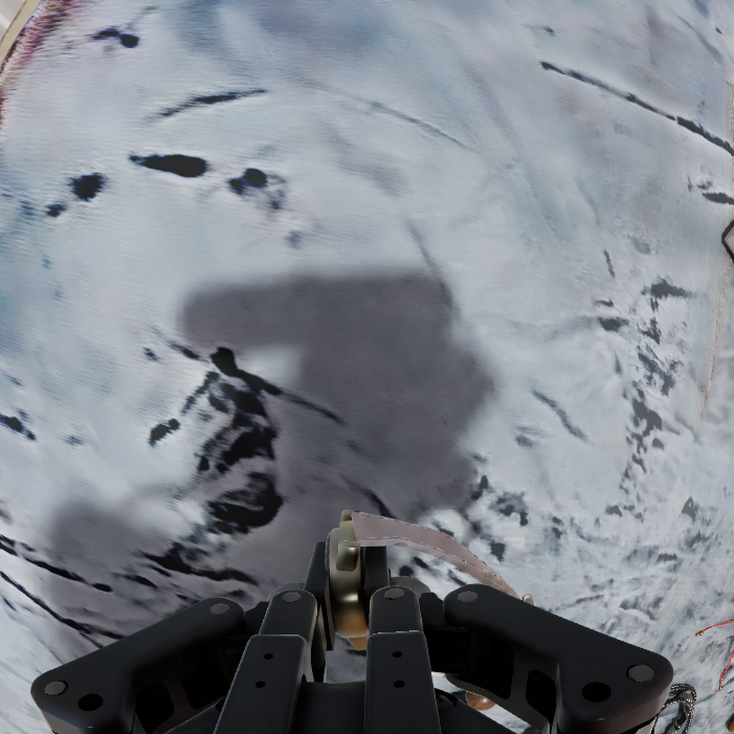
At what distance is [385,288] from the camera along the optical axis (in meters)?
0.216

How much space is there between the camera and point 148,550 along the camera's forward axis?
0.224 m

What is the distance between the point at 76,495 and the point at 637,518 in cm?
32.3

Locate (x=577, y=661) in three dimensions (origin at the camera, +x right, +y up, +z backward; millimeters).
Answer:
(40, -57, -69)

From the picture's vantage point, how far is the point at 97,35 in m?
0.209

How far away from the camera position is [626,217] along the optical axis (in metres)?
0.218

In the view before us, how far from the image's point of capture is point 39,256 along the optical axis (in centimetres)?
21.4

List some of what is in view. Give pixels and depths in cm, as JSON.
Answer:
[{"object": "wristwatch", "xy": [357, 524], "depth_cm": 13.8}, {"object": "black braided bracelet", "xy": [673, 731], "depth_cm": 21.9}]

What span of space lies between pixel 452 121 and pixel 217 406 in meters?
0.191

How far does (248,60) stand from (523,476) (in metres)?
0.272

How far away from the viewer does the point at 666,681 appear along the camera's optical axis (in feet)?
0.185

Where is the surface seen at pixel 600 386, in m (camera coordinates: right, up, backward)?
(0.123, -0.010, -0.220)

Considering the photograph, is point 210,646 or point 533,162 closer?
point 210,646

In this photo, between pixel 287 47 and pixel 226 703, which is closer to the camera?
pixel 226 703

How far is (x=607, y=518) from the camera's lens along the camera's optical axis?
0.725 feet

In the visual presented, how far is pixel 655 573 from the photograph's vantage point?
225mm

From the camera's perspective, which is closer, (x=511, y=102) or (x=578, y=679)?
(x=578, y=679)
